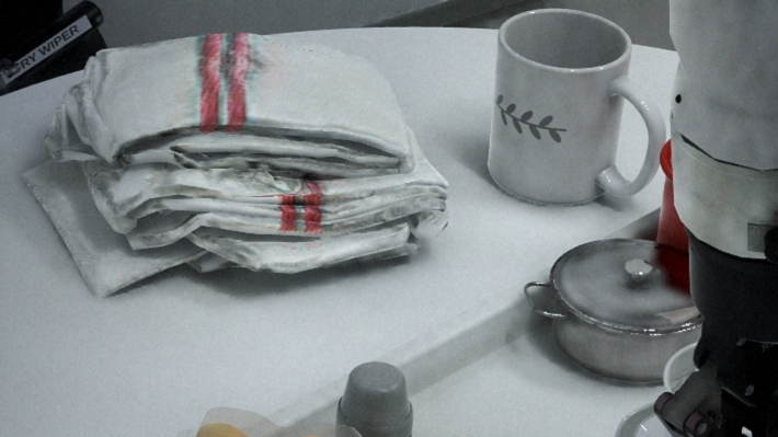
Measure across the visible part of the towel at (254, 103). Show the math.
Physical size ≈ 20.5 cm
Opposite edges: (63, 97), (400, 108)
Size in pixels = √((400 - 63)² + (108 - 97)²) = 337 px
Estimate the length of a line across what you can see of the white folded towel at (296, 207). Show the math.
Physical size ≈ 22.9 cm
Opposite edges: (58, 230), (446, 193)
Size in pixels = √((446 - 58)² + (230 - 193)²) = 390 px
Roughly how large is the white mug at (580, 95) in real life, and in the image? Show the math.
Physical size ≈ 12.1 cm
Opposite edges: (572, 204), (587, 13)
Size in pixels = √((587 - 572)² + (204 - 13)²) = 192 px
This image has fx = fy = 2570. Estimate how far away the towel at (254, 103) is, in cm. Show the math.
Depth = focal length × physical size / size in pixels = 2570 × 20.5 / 337 = 156.3 cm
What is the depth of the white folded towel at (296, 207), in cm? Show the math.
Depth = focal length × physical size / size in pixels = 2570 × 22.9 / 390 = 150.9 cm
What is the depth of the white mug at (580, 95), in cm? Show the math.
Depth = focal length × physical size / size in pixels = 2570 × 12.1 / 192 = 162.0 cm
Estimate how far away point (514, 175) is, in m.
1.585
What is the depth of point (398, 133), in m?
1.506
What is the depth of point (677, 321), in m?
1.411
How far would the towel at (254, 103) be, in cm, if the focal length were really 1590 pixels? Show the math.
Depth = focal length × physical size / size in pixels = 1590 × 20.5 / 337 = 96.7 cm
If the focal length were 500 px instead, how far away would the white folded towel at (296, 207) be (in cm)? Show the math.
Depth = focal length × physical size / size in pixels = 500 × 22.9 / 390 = 29.4 cm
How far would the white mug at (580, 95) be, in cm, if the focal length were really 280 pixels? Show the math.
Depth = focal length × physical size / size in pixels = 280 × 12.1 / 192 = 17.6 cm
